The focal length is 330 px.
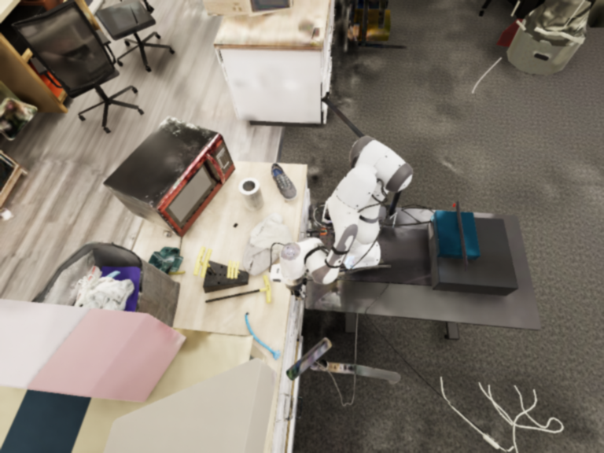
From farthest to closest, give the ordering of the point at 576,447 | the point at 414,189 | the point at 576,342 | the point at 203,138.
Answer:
the point at 414,189, the point at 576,342, the point at 576,447, the point at 203,138

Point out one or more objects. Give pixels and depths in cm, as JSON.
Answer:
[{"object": "grey cloth", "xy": [258, 257], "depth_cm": 154.0}, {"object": "pale cloth", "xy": [271, 228], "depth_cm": 159.5}]

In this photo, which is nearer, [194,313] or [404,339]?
[194,313]

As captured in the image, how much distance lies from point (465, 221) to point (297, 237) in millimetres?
800

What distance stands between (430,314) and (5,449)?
157.0cm

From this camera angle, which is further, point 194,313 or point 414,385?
point 414,385

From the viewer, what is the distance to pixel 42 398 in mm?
1006

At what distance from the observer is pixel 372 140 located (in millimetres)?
1051

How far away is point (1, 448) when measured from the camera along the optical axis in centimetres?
94.6

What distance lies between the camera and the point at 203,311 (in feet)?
4.794

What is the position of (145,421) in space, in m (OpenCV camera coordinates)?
(-0.343, 0.425, 0.718)

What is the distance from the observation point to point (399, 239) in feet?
5.542

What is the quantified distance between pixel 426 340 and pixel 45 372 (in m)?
2.035

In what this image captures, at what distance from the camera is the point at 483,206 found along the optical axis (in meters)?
2.616

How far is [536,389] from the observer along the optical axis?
1999 millimetres

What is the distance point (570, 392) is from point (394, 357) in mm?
1042

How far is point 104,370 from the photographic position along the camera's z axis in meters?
0.776

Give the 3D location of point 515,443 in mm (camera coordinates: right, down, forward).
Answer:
(1217, 1240, 1874)
